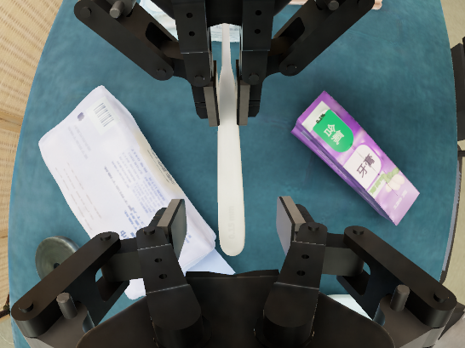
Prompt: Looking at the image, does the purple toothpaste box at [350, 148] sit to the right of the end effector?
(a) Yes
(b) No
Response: a

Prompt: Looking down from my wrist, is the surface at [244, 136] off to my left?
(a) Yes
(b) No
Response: b

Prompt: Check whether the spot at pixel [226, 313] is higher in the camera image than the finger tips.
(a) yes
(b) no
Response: b

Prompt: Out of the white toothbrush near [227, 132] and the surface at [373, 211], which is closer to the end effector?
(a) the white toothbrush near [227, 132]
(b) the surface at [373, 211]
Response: a

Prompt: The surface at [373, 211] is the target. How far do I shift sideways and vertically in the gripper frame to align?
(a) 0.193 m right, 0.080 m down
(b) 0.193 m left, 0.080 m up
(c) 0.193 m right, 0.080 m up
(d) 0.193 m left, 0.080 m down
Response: a

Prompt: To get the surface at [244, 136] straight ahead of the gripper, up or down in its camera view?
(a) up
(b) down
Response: a

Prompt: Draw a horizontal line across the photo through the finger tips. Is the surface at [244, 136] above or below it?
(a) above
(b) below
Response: a

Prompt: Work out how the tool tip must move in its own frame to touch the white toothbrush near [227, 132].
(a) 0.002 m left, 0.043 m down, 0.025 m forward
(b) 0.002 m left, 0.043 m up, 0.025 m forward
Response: b

